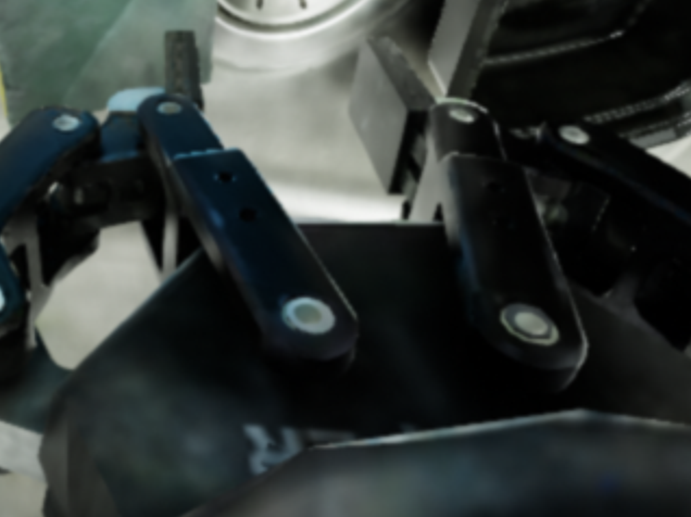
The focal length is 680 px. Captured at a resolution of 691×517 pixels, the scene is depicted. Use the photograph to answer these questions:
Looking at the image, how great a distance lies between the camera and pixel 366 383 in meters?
0.083

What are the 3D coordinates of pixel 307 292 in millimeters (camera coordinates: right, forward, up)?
(-6, 84, -3)

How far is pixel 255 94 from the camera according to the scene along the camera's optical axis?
0.874 ft

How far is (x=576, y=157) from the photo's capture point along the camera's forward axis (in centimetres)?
13.1

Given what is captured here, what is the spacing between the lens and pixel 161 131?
11.2cm

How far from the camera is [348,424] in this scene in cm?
7.9

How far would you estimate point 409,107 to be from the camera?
0.461ft

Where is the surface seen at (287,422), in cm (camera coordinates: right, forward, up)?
(-0.7, 7.7, -1.7)

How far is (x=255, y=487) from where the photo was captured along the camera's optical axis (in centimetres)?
5.1

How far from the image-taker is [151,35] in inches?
7.77

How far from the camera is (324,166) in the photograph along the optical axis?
321mm

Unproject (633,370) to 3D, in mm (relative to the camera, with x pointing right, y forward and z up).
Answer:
(31, 96, -12)
